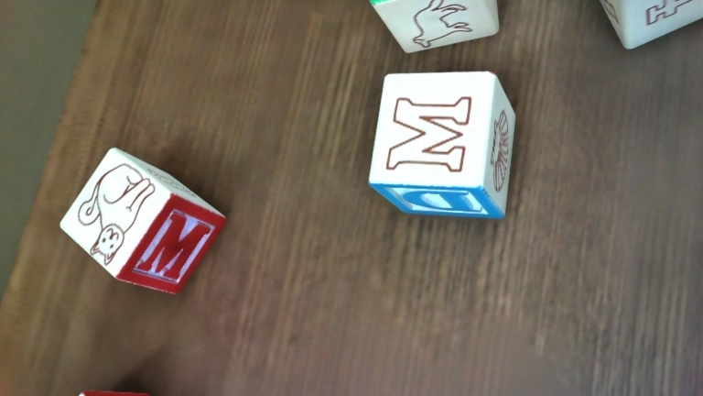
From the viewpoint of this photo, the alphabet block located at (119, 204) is 20.9 centimetres away.
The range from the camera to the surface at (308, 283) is 21.2 centimetres.
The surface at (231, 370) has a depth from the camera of 21.4 centimetres.
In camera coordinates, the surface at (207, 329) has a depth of 22.1 centimetres.
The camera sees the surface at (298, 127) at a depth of 22.9 centimetres.
